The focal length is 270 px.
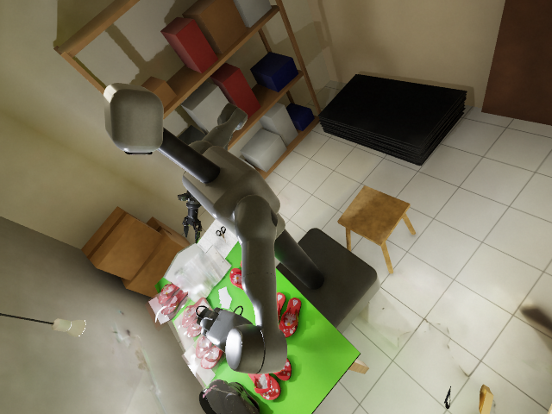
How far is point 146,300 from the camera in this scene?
238.8cm

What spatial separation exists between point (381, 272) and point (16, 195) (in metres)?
2.54

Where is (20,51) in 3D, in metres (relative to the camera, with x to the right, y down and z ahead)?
(-1.470, -0.895, 1.559)

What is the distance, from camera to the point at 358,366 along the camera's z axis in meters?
1.33

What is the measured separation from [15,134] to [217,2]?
5.025 ft

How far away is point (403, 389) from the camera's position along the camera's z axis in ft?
4.83

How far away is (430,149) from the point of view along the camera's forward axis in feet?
6.90

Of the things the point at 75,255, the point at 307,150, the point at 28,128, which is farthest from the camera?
the point at 307,150

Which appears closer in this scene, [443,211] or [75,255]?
[443,211]

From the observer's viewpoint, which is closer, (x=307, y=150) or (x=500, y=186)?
(x=500, y=186)

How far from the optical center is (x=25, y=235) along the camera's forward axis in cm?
188.2

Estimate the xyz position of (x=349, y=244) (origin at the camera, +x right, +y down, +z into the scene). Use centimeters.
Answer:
(51.5, 26.2, 189.5)

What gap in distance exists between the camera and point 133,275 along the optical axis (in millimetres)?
2138

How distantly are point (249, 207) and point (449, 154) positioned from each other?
1.97 metres

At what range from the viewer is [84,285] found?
1.89 metres

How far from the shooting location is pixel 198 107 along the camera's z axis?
2.00m

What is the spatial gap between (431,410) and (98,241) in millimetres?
2377
